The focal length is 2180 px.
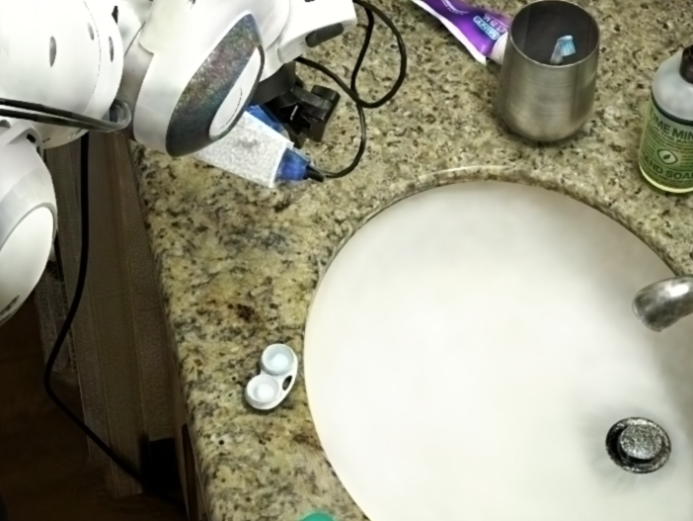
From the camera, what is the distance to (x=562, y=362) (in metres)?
1.98

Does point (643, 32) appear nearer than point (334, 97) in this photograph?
No

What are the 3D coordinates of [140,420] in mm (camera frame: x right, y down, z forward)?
(-241, 187, 2554)

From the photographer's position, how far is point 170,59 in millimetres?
1481

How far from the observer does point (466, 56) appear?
2.00 meters

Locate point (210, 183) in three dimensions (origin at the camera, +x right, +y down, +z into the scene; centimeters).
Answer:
(-11.9, -6.7, 190.3)

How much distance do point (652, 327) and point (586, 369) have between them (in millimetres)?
228

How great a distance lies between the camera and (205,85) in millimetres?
1486

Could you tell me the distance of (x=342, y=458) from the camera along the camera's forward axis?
183.7cm

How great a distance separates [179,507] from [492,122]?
2.998 ft

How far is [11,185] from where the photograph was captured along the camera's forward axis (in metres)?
1.12

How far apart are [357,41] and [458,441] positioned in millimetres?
381

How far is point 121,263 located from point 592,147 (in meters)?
0.60

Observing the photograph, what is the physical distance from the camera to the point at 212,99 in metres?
1.49

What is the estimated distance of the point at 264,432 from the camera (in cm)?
175.4

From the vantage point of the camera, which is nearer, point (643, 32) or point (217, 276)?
point (217, 276)

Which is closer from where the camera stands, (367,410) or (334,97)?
(334,97)
